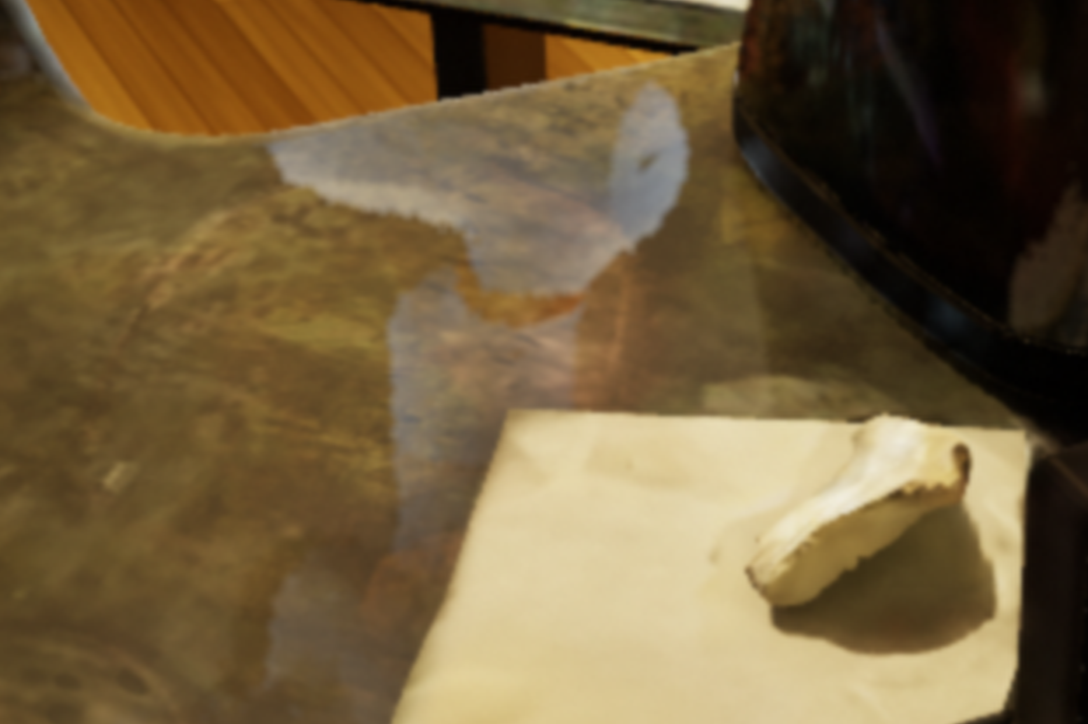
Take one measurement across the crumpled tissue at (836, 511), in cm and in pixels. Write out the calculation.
Real span ≈ 6.6 cm
Endpoints: (745, 572), (954, 433)
Apparent span = sqrt((954 - 745)^2 + (572 - 433)^2) = 251 px
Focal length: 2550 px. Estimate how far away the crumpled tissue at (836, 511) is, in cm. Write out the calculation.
Distance = focal length * real span / apparent span = 2550 * 6.6 / 251 = 67.1 cm
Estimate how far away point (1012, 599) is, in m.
0.655
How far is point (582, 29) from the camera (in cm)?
135.0
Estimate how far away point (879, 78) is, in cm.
77.2
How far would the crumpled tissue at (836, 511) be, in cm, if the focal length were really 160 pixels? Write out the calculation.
Distance = focal length * real span / apparent span = 160 * 6.6 / 251 = 4.2 cm
